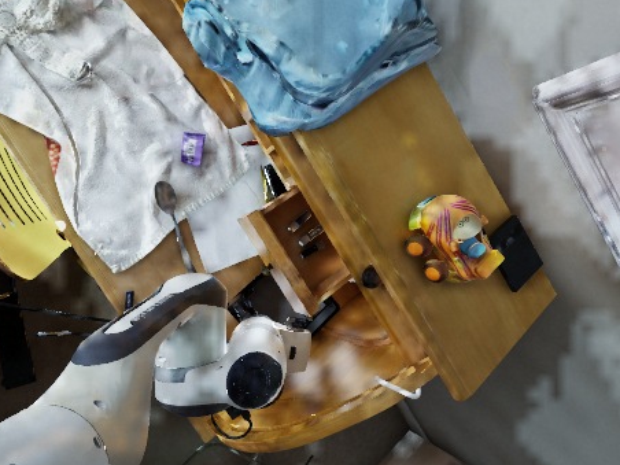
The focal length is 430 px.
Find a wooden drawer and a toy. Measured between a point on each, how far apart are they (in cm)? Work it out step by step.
Wooden drawer: pixel (283, 243), depth ≈ 79.6 cm
Toy: pixel (456, 225), depth ≈ 57.0 cm
Difference in the image plane ≈ 26.0 cm
Depth difference = 79.6 − 57.0 = 22.6 cm
Straight-line distance = √(difference in the image plane² + depth difference²) = √(26.0² + 22.6²) = 34.4 cm
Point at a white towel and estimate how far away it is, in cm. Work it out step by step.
Location: (74, 82)
Edges: (45, 142), (164, 47)
Apparent span = √((164 − 45)² + (142 − 47)²) = 152 px
True span ≈ 30.0 cm
Distance from the camera = focal length × true span ÷ apparent span = 430 × 30.0 ÷ 152 = 84.9 cm
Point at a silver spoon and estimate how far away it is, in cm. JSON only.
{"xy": [170, 199], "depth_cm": 88.1}
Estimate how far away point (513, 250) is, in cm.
67.1
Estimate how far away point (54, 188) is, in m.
0.808
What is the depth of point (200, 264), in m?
0.892
